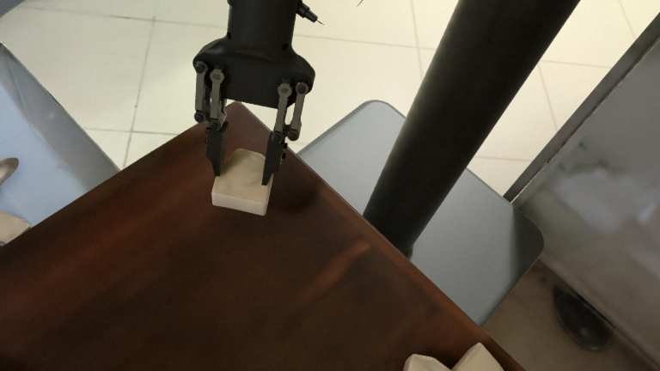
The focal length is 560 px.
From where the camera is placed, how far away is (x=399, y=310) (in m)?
0.503

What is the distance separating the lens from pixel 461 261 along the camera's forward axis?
122.4 cm

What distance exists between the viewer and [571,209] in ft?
4.115

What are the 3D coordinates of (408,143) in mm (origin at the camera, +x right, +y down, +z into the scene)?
(128, -68, 905)

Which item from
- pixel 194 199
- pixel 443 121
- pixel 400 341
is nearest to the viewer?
pixel 400 341

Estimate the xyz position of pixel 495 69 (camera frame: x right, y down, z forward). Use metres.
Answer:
(0.209, -0.147, 0.702)

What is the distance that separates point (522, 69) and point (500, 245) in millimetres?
639

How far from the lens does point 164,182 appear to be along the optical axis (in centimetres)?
53.1

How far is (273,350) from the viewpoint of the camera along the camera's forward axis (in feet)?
1.531

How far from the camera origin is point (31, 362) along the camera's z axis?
1.419 ft

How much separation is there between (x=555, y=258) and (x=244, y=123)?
1.058 metres

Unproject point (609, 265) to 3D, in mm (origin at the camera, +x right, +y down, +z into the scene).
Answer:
(637, 183, 1264)

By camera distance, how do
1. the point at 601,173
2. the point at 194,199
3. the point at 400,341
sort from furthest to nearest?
the point at 601,173 → the point at 194,199 → the point at 400,341

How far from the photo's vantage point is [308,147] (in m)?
1.318

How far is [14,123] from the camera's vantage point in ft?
2.997

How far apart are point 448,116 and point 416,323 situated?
1.262 feet

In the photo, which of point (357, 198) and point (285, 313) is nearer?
point (285, 313)

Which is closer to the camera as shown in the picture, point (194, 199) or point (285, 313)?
point (285, 313)

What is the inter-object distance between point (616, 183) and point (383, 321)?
836 millimetres

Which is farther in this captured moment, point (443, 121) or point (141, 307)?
point (443, 121)

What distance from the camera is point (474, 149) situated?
869 mm

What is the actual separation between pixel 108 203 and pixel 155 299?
0.105 metres

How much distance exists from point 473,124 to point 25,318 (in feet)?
1.982
